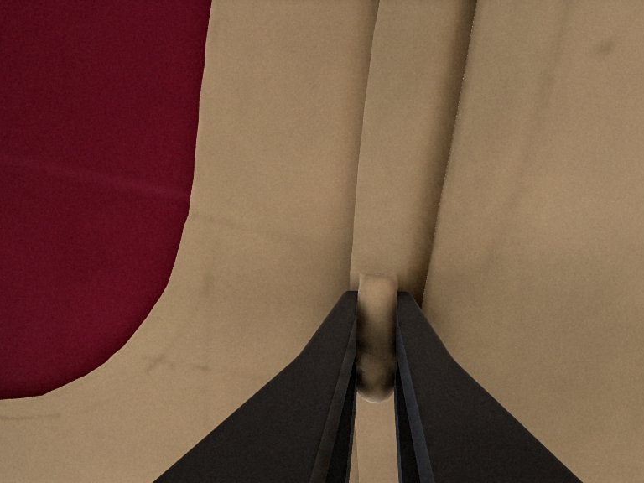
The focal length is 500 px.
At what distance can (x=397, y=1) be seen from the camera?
0.09 m

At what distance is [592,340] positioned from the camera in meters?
0.12

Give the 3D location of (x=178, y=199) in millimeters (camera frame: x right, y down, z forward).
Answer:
(-34, -10, 122)

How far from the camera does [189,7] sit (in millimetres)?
99

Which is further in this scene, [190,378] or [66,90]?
[190,378]

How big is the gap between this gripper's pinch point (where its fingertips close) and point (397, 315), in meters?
0.02

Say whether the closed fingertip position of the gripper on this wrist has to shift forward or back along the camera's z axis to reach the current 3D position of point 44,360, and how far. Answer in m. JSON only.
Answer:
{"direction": "forward", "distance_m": 0.037}

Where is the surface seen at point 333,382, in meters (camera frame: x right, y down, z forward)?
(0.002, 0.021, 0.074)

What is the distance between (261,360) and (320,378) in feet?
0.22

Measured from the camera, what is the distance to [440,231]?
0.10 metres

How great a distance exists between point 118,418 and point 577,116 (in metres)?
0.15

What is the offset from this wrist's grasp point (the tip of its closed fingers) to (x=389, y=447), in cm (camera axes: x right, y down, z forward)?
(0.7, 4.5, 3.1)

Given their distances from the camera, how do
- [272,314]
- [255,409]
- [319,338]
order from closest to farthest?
[255,409] → [319,338] → [272,314]

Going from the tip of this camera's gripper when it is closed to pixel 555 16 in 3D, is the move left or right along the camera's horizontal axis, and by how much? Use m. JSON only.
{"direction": "right", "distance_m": 0.027}

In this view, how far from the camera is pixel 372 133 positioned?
10.0cm

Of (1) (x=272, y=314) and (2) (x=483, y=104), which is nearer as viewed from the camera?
(2) (x=483, y=104)

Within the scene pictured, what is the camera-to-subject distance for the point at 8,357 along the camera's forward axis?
156mm

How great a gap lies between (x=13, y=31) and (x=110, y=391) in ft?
0.33

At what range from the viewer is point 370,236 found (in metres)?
0.11

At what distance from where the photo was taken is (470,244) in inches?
4.14

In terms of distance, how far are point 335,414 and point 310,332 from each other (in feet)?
0.19

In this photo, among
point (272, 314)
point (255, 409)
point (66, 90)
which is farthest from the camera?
point (272, 314)

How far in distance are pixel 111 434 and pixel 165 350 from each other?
1.75 inches

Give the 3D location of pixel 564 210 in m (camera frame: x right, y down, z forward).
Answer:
(0.050, -0.007, 0.102)

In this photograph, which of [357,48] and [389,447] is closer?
[357,48]

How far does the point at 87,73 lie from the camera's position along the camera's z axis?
4.26 inches

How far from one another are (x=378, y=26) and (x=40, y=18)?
0.222 ft
